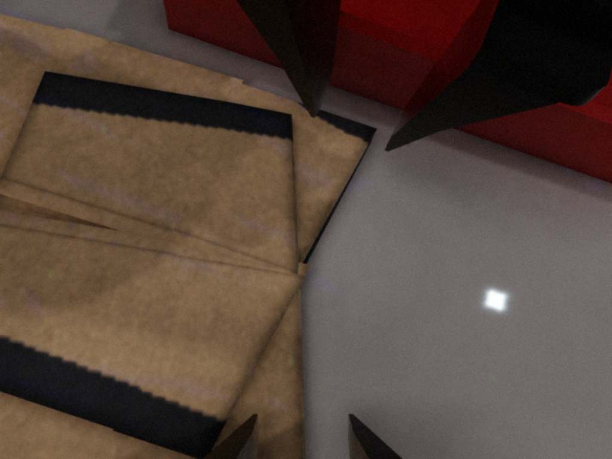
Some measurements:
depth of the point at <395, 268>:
19.0 cm.
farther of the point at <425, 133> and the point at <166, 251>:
The point at <166, 251>.
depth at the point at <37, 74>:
17.8 cm.
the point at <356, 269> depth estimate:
18.7 cm.
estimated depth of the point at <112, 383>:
14.5 cm.
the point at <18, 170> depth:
16.0 cm.
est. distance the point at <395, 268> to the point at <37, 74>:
17.9 cm.
